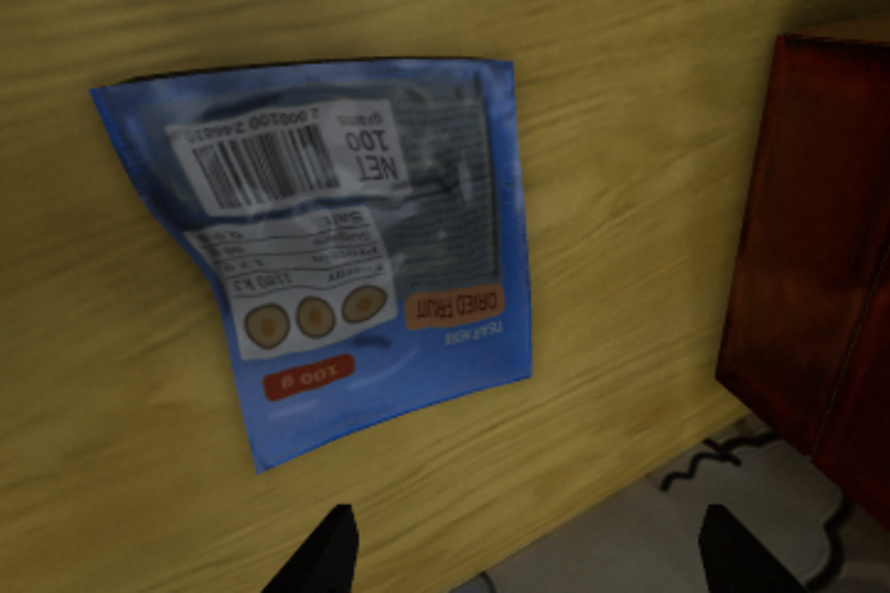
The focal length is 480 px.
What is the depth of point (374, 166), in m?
0.165
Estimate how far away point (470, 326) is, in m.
0.221
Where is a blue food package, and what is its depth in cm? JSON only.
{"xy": [345, 333], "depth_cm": 19.1}
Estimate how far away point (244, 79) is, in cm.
14.6
